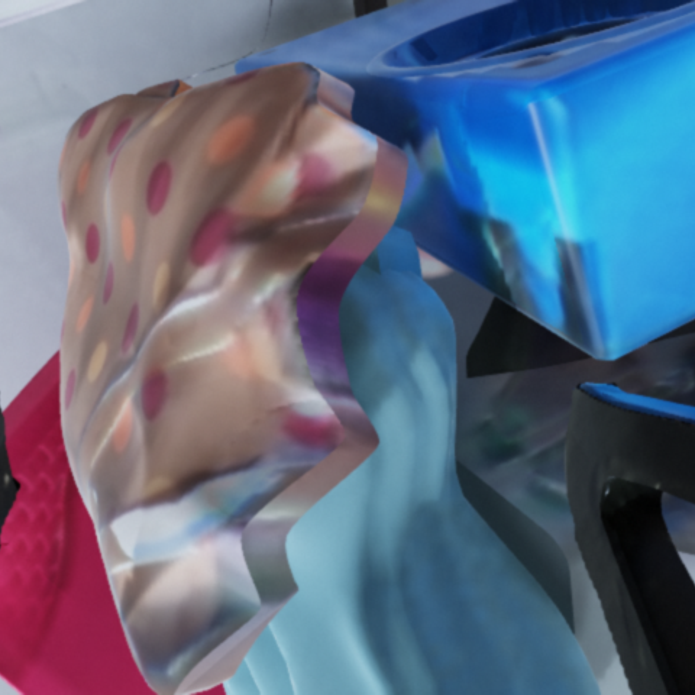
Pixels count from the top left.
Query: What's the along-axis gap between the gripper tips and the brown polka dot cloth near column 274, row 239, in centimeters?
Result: Approx. 4.2 cm
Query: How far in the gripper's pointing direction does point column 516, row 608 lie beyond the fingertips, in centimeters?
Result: Approx. 3.0 cm
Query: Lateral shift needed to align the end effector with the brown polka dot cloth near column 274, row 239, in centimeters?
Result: Left: 0.2 cm
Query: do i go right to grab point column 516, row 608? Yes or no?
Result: Yes
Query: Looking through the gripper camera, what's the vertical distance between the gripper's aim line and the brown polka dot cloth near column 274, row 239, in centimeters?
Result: Up: 1.4 cm
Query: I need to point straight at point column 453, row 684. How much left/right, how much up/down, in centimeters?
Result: Right: 3.1 cm / down: 6.5 cm
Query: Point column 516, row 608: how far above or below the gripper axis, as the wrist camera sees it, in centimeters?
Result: Down: 5.9 cm
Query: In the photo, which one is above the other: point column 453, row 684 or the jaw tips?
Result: The jaw tips
